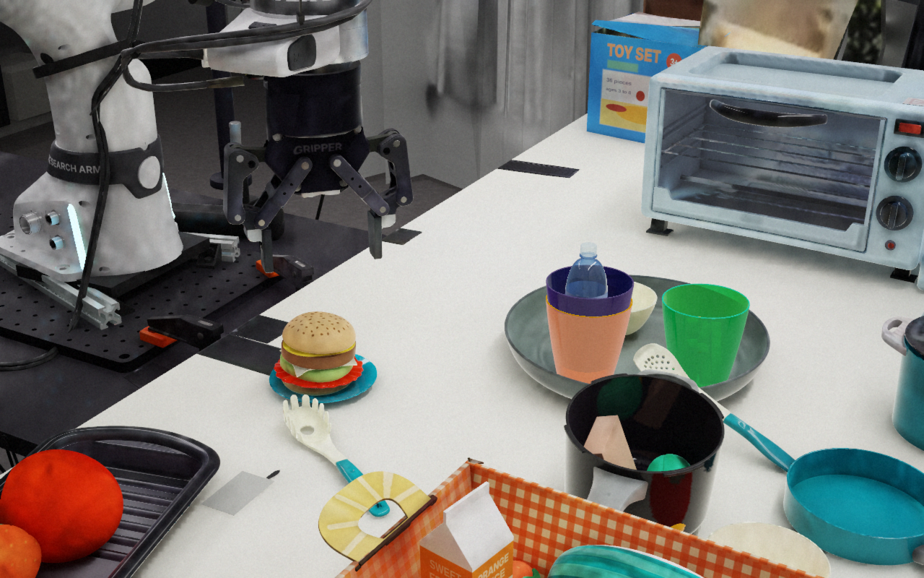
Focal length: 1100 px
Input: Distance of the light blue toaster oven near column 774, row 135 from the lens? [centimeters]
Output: About 121.9 cm.
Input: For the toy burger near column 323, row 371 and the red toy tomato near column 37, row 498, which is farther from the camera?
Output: The toy burger, it's more distant.
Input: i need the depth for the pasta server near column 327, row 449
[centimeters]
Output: 90.6 cm from the camera.
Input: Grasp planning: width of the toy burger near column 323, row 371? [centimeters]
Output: 7.9 cm, roughly.
